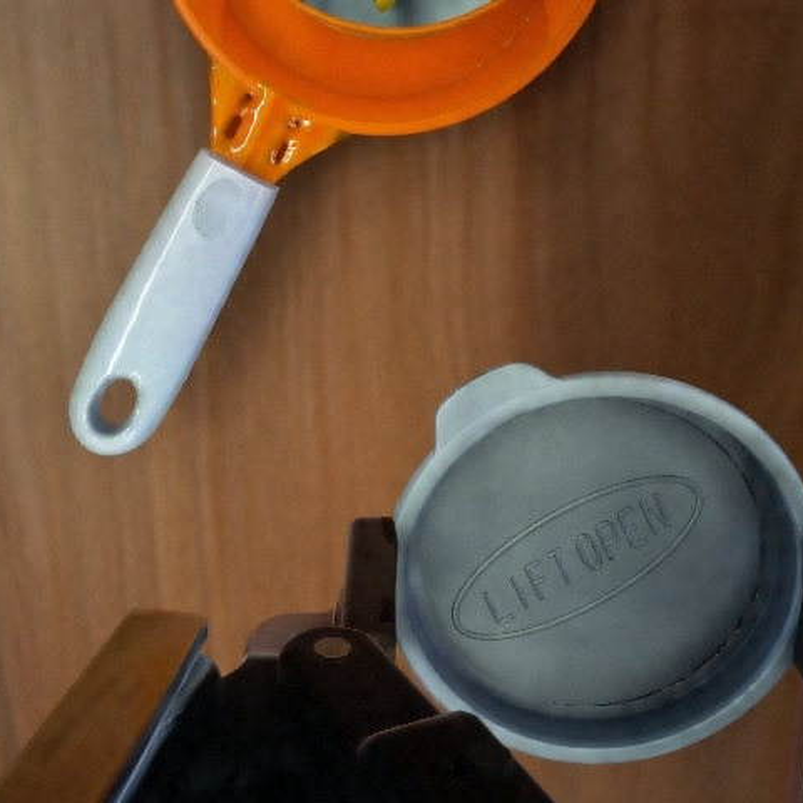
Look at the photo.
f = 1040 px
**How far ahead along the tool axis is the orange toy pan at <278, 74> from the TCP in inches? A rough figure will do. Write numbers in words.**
three inches

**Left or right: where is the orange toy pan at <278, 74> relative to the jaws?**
left

